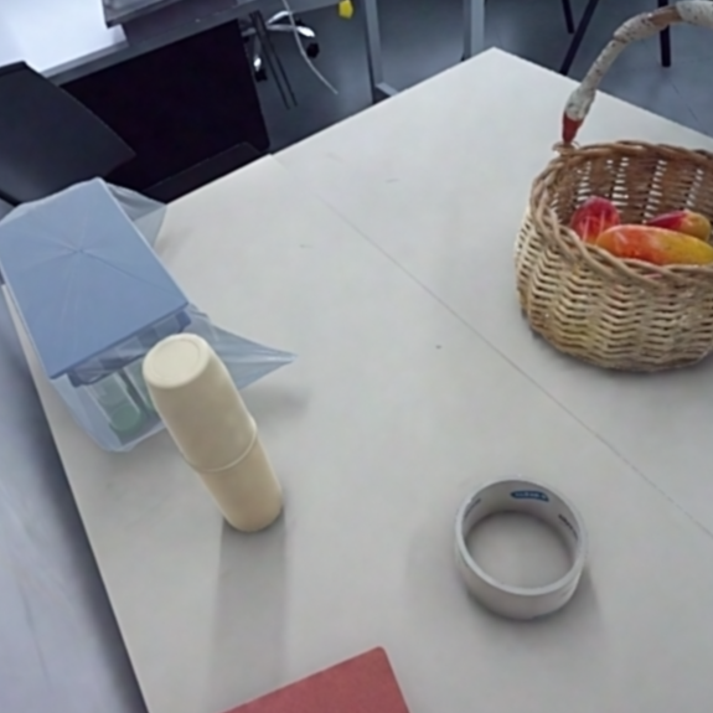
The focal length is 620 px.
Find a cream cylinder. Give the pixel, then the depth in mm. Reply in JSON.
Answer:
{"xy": [257, 500], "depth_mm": 479}

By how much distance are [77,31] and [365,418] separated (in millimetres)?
1294

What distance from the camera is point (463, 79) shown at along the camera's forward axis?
0.928 metres

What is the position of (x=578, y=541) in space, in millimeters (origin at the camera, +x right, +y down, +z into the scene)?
(149, 125, 438)

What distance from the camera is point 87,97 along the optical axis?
1849 millimetres

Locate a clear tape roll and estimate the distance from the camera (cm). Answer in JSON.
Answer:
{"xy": [505, 496], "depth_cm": 48.1}

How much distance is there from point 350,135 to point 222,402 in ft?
1.951

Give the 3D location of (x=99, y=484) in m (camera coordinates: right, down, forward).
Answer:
(-0.235, 0.117, 0.558)

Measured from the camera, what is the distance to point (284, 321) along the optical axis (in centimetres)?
66.0

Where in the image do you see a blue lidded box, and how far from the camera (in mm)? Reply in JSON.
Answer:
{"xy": [71, 300], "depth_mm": 517}

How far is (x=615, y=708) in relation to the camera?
40.8cm

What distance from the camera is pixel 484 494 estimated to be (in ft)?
1.535

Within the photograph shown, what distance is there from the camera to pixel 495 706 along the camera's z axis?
41.5 centimetres

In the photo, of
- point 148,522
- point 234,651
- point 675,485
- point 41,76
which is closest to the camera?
point 234,651

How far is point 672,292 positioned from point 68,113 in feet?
3.802

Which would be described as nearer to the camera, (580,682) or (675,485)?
(580,682)

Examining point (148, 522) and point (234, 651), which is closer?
point (234, 651)

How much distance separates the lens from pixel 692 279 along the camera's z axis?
482 millimetres

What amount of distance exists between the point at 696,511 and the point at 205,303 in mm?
502

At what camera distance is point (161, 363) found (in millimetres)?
378
